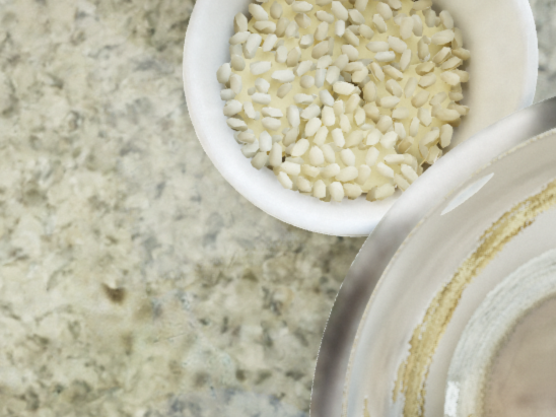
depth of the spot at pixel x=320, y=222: 27.9 cm
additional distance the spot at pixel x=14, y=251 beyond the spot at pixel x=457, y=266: 4.9 cm
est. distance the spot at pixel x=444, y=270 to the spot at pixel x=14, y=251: 19.7 cm
